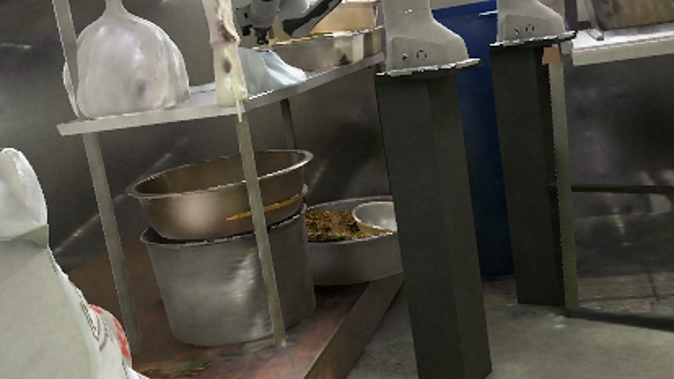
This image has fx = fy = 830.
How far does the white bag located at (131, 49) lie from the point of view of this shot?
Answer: 6.9 ft
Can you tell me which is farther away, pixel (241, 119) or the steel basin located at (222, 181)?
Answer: the steel basin located at (222, 181)
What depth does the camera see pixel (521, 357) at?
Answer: 7.4 ft
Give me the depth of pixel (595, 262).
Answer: 9.5 ft
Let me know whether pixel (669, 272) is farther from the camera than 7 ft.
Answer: yes
